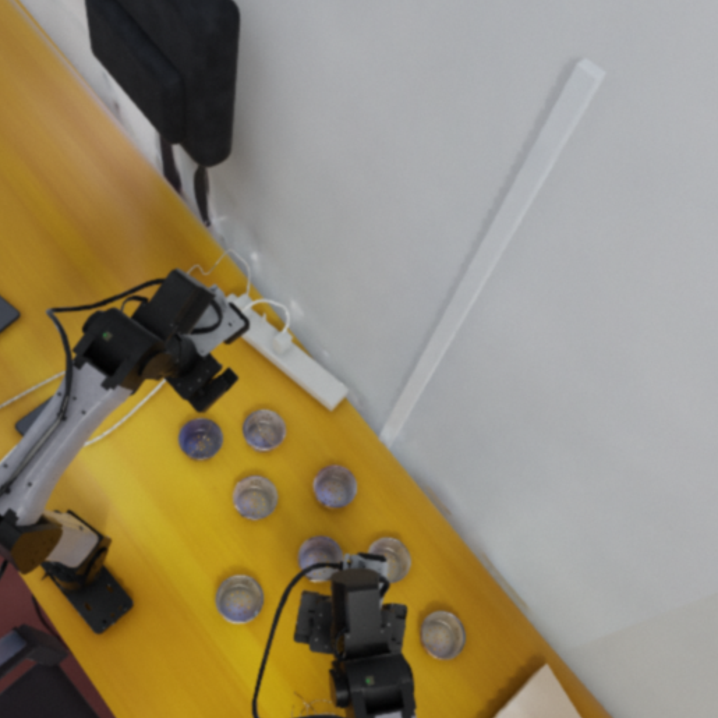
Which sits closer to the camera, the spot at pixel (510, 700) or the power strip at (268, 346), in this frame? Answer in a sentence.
The closer one is the spot at pixel (510, 700).
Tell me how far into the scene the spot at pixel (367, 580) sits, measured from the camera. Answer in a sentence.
It's about 0.98 m away.
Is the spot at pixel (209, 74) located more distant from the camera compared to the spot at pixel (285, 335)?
no
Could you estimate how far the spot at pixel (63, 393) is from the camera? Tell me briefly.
Approximately 0.91 m.
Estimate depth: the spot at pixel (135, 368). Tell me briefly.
0.91 m or so.
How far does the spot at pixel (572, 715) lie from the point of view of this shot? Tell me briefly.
Depth: 1.31 m.
